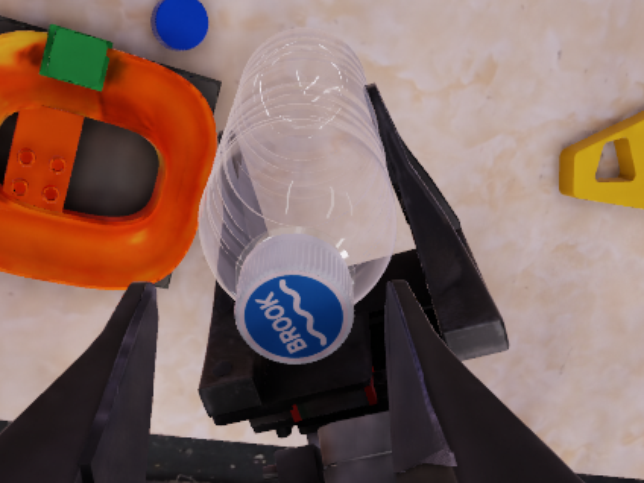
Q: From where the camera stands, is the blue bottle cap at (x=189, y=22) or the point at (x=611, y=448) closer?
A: The blue bottle cap at (x=189, y=22) is the nearer one.
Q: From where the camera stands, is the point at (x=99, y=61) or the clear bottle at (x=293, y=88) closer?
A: The clear bottle at (x=293, y=88) is the nearer one.
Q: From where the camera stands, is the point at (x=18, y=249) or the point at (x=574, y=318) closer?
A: The point at (x=18, y=249) is the nearer one.
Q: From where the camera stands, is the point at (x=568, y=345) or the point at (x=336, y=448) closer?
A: The point at (x=336, y=448) is the nearer one.
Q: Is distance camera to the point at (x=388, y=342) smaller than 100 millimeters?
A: no
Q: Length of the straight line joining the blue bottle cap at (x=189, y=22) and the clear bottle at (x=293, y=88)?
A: roughly 171 millimeters
